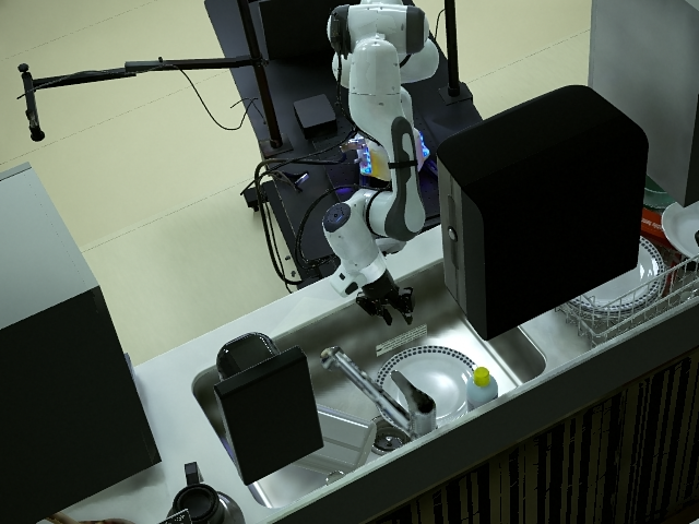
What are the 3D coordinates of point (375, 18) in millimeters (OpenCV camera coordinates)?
(54, -518, 2749)

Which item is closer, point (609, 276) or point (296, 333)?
point (609, 276)

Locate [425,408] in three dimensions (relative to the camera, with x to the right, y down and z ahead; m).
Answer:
(0.154, 0.298, 2.629)

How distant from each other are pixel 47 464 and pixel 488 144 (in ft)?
3.13

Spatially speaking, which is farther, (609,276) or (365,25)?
(365,25)

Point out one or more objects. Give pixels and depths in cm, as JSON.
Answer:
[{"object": "mini computer", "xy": [321, 119], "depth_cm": 351.6}, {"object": "sink faucet spout", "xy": [359, 379], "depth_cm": 272.9}]

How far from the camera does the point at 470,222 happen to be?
7.597 ft

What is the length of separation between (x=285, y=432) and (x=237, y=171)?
2426 millimetres

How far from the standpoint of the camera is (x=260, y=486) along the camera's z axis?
2919 mm

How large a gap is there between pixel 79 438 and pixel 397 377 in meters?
0.79

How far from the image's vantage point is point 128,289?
4327mm

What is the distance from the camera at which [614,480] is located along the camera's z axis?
3.14 metres

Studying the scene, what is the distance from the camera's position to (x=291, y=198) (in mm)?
3403

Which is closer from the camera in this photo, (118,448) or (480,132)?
(118,448)

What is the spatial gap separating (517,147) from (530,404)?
62.4 centimetres

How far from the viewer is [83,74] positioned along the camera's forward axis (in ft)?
10.95

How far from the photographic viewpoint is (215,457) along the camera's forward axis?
2.81 metres

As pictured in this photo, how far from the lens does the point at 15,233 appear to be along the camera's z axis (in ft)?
6.54
